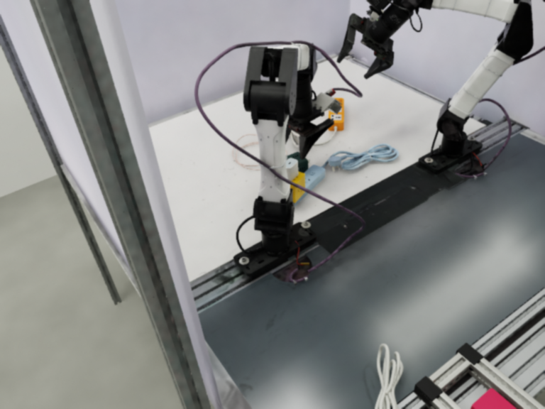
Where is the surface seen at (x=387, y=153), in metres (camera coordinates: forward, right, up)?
(1.415, 0.332, 0.148)

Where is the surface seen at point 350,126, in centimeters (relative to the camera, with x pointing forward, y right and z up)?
(158.7, 25.1, 25.3)

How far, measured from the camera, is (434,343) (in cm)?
95.9

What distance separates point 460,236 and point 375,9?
59.2cm

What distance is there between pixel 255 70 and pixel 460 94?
61.5cm

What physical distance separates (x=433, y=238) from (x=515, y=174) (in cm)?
36.1

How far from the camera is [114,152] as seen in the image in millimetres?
504

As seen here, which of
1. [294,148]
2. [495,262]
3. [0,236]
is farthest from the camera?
[0,236]

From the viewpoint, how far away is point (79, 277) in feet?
7.21

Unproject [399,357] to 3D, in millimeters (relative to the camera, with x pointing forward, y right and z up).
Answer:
(902, 234, -281)

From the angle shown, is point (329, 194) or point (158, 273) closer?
point (158, 273)

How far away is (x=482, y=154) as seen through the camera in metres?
1.42

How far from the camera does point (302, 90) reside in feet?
3.88

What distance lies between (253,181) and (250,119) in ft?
1.13

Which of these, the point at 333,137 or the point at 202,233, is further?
the point at 333,137

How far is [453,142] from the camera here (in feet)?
4.42

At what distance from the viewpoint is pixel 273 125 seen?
95.6 cm

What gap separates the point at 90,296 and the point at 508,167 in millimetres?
1692

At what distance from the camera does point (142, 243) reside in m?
0.59

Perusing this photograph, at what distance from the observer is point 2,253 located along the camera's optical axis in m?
2.35

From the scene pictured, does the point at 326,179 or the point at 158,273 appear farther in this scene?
the point at 326,179

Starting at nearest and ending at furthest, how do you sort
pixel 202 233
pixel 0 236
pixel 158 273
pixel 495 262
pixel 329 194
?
pixel 158 273
pixel 495 262
pixel 202 233
pixel 329 194
pixel 0 236

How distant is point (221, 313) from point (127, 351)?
100.6 centimetres
